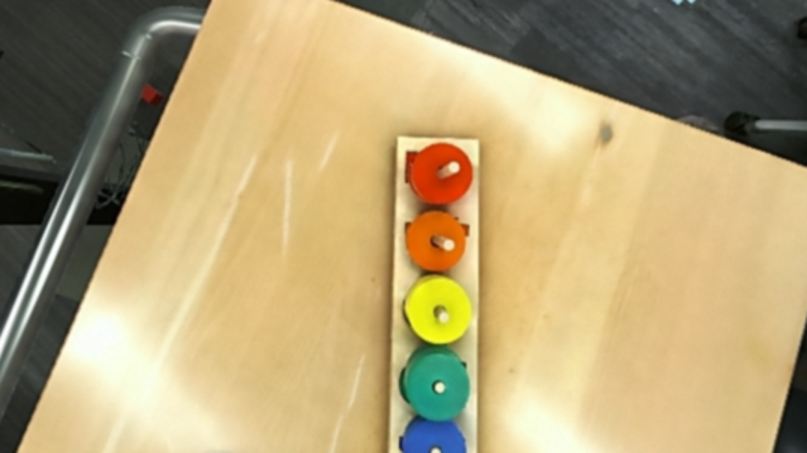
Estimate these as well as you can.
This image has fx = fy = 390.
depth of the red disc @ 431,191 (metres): 0.234
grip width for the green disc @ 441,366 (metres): 0.036
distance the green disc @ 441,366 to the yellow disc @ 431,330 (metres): 0.021
